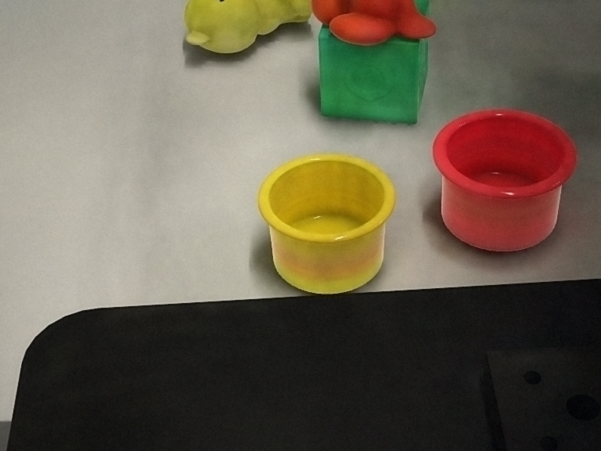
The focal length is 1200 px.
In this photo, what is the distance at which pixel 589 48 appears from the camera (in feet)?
2.365

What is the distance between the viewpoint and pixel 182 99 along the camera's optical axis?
0.697 metres

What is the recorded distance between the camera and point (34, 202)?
63.0cm

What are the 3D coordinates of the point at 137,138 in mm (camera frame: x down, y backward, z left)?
(-48, -669, 91)

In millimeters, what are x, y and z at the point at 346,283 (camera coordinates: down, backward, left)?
(27, -563, -21)

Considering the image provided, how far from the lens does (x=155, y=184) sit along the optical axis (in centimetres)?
63.8

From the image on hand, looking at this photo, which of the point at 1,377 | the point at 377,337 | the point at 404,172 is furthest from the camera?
the point at 404,172

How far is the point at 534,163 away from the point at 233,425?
0.289 metres

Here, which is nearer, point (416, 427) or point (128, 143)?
point (416, 427)

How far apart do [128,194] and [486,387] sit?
302mm

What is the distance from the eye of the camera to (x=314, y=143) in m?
0.659

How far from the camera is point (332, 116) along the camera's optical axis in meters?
0.675

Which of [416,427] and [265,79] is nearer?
[416,427]

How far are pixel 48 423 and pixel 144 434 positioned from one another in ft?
0.101

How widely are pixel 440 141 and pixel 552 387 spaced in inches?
9.38

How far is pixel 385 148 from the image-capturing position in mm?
654

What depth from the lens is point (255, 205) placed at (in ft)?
2.038
